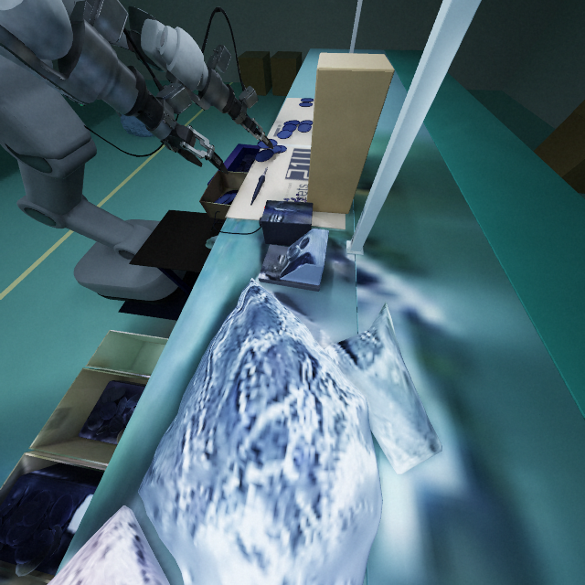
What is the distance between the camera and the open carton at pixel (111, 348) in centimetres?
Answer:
Approx. 90.1 centimetres.
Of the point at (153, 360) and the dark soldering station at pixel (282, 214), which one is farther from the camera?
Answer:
The point at (153, 360).
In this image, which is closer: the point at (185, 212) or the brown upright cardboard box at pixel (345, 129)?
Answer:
The brown upright cardboard box at pixel (345, 129).
